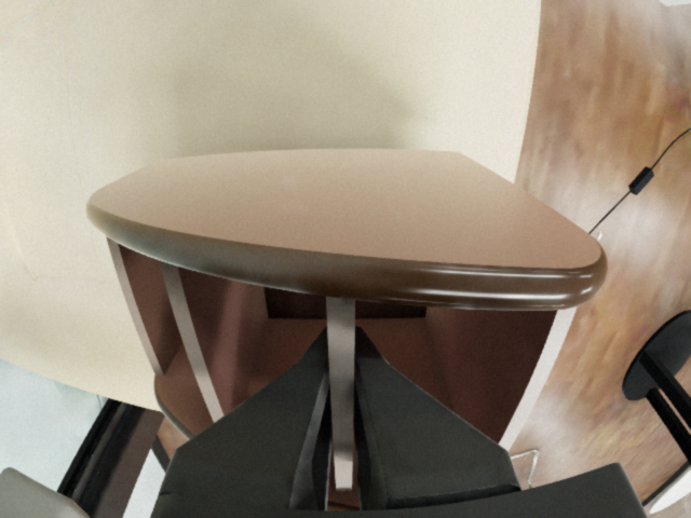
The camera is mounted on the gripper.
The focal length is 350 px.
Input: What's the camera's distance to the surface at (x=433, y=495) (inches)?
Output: 1.4 in
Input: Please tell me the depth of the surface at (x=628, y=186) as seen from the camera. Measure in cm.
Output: 94.6 cm
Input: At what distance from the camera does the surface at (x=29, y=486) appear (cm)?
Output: 27.8 cm
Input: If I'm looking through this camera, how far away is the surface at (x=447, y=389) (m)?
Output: 0.147 m
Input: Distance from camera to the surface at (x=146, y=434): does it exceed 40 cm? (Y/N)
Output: Y
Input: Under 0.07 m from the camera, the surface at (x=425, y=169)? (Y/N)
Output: N
